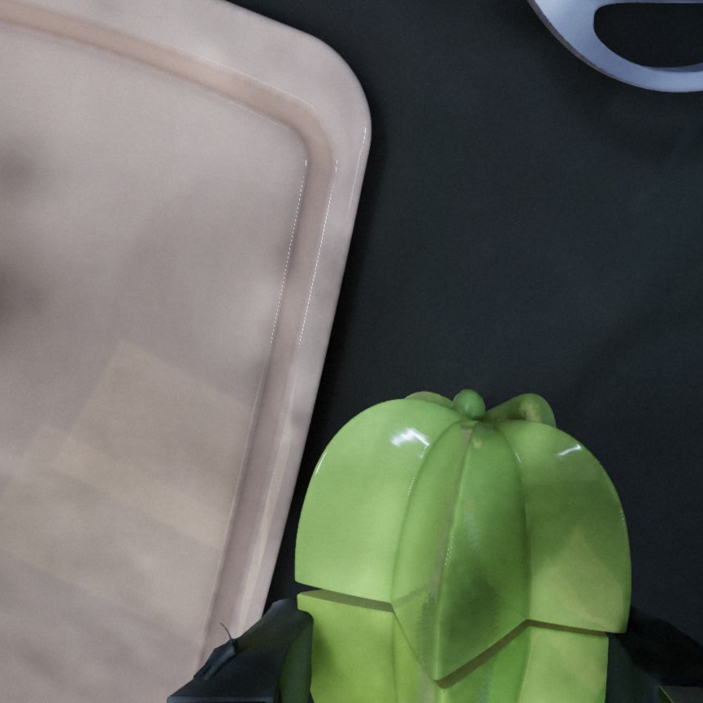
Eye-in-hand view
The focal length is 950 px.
### Between the surface at <237, 403> and the green toy vegetable at <410, 509>, which is further from where the shot was taken?
The surface at <237, 403>

### What's the depth of the surface at <544, 279> in this frame?
~21.5 centimetres

### Please verify whether the lens is less than 53 centimetres from the surface at <57, 533>.
Yes

### Quick check: how far is the green toy vegetable at <410, 509> from the surface at <544, 279>?
~10.0 centimetres

### Between the surface at <181, 450> and the surface at <666, 475>, what's the distance?
~11.8 centimetres

### How far from the surface at <57, 533> is the surface at <193, 191>?
~9.3 centimetres

